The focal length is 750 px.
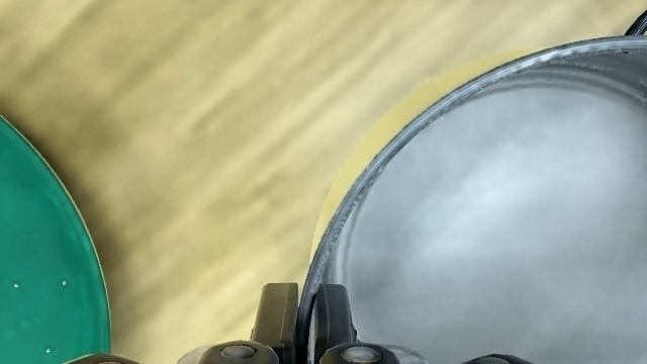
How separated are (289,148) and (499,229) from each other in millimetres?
88

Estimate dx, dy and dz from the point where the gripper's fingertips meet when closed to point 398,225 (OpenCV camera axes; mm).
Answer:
(22, -19, 33)

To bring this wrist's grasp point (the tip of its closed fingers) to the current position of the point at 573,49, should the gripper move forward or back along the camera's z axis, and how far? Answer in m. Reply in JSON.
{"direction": "back", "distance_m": 0.031}

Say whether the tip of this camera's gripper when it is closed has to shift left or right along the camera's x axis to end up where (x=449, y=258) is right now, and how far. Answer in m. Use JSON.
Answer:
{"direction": "right", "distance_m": 0.035}

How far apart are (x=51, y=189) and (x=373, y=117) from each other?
0.11m

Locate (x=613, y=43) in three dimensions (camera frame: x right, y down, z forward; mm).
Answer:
(48, -23, 124)

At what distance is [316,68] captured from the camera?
24.8 cm

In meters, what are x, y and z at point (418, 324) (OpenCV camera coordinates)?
(0.024, 0.037, 0.193)

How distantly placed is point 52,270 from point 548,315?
16.5 centimetres

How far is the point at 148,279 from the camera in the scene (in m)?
0.26

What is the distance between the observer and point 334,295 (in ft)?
0.47

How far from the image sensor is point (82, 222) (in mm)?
234

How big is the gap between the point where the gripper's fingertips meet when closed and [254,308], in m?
0.11

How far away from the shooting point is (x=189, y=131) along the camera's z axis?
252 millimetres

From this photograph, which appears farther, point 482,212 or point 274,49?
point 274,49

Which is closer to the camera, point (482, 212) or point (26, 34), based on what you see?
point (482, 212)

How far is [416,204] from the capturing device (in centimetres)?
18.8

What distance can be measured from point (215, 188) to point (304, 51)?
5.5cm

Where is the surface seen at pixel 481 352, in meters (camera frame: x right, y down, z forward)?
(0.041, 0.044, 0.194)

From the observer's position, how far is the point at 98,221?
25.7 cm

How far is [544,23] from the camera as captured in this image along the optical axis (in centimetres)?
24.6

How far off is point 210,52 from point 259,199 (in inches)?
2.05

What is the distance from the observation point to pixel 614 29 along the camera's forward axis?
0.809ft

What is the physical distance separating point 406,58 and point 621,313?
105 mm
